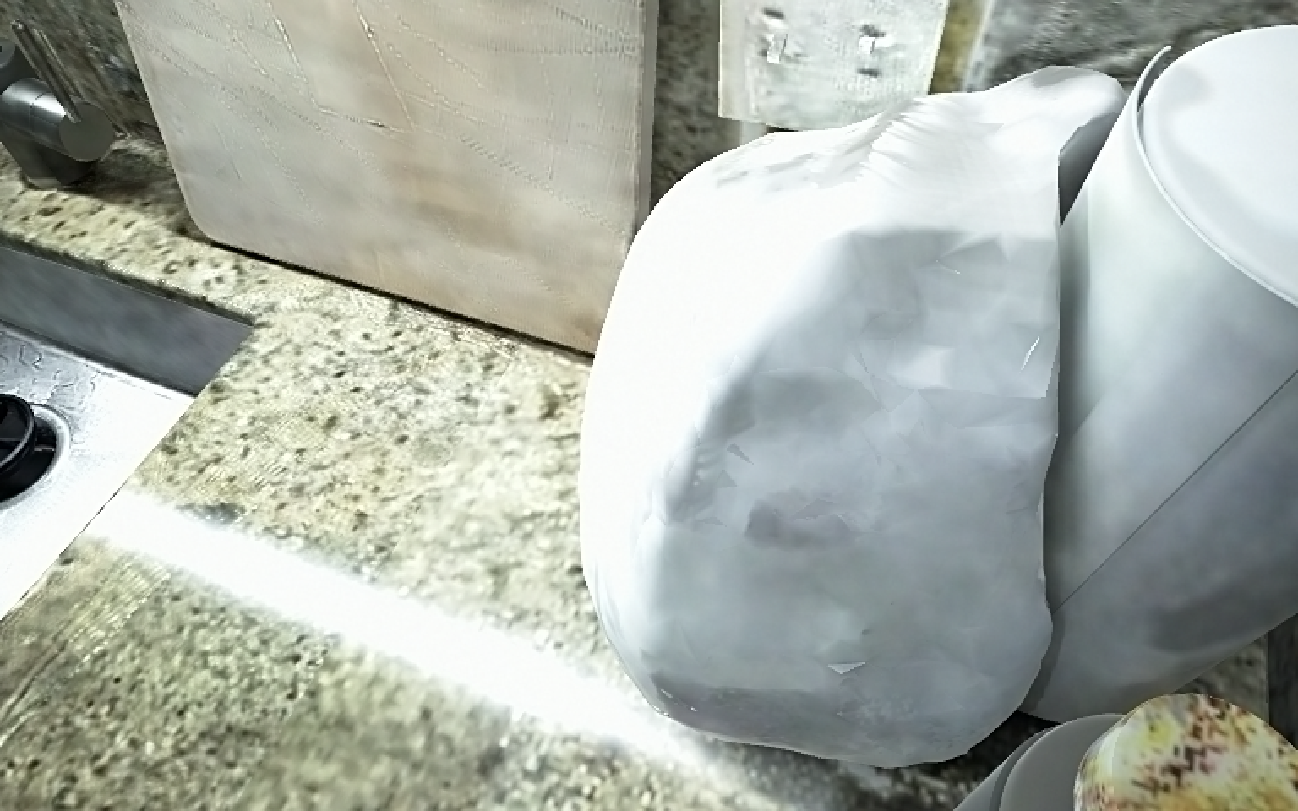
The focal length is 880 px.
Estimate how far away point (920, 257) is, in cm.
28.8
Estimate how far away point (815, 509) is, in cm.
31.9
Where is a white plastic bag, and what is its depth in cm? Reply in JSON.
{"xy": [790, 512], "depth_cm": 32.1}
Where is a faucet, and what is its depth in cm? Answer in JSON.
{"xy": [41, 141], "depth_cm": 64.2}
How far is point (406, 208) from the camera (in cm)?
56.1
